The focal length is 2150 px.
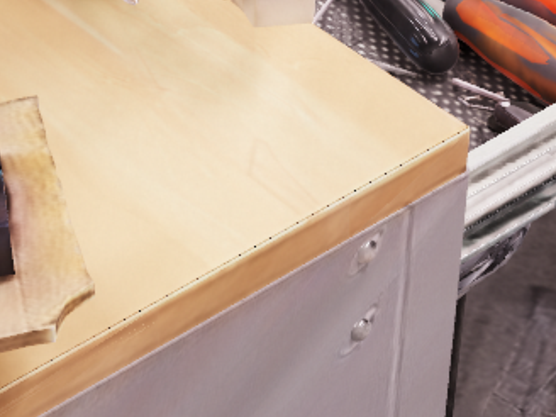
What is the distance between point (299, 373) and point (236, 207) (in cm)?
7.8

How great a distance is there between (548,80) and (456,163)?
7.92 inches

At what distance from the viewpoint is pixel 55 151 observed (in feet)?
2.623

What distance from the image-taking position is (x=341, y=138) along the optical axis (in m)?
0.809

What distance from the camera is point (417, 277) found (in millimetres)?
840

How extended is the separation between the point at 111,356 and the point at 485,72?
37.5 centimetres

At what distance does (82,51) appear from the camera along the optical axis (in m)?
0.849

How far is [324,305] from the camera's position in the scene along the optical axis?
80.5cm

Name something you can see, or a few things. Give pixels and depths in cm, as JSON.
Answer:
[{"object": "black screwdriver handle", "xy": [433, 51], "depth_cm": 103.0}, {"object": "silver ring clamp", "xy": [272, 0], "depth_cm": 79.1}]

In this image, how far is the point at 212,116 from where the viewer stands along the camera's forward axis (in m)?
0.818

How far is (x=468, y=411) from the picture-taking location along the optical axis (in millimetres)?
1935

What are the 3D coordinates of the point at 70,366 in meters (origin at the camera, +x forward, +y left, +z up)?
(0.720, 0.070, -0.053)

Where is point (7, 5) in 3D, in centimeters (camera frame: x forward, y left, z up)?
(87.2, 11.0, 8.3)

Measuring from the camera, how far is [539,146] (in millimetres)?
953
